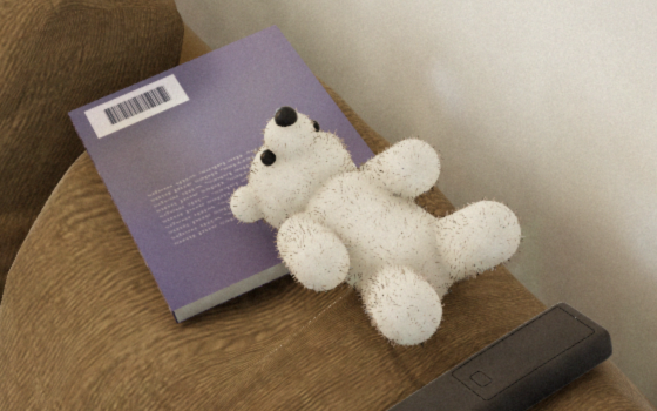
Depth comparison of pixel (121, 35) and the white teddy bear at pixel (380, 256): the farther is pixel (121, 35).
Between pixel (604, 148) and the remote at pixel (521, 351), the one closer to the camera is the remote at pixel (521, 351).
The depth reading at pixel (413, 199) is 101.2 centimetres.
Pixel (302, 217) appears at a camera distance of 100.2 centimetres.
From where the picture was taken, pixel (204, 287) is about 103.3 centimetres away.
